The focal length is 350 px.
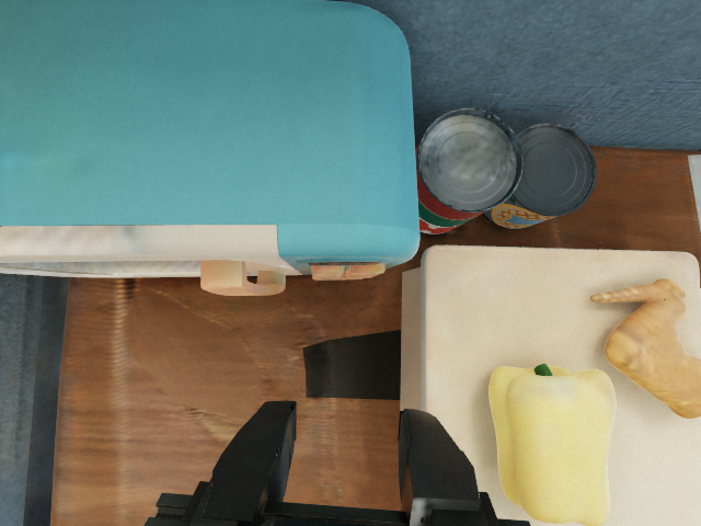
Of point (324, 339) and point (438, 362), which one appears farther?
point (324, 339)

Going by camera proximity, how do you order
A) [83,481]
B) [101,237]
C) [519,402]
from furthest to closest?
[83,481], [519,402], [101,237]

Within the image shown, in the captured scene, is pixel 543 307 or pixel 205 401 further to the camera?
pixel 205 401

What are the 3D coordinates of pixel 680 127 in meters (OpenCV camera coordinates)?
(0.252, -0.103, 0.270)

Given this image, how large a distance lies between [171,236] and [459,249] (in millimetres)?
133

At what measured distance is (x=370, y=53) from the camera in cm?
14.2

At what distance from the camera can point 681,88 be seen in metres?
0.219

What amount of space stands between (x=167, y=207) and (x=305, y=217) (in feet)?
0.163

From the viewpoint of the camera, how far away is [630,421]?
18.0cm

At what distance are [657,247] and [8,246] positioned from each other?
1.355ft

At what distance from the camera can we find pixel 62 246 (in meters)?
0.126

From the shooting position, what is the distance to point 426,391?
0.177 metres

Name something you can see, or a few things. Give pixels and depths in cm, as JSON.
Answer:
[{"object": "chicken wing toy", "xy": [659, 345], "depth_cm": 16.3}, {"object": "yellow bell pepper toy", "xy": [552, 425], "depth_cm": 13.9}]

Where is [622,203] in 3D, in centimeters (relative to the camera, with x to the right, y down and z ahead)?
(22.8, -5.0, 29.7)

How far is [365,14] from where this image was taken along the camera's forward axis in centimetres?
14.3

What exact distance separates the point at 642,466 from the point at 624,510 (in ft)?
0.076

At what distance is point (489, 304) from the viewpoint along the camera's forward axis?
181 millimetres

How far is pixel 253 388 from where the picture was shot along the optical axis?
0.269 m
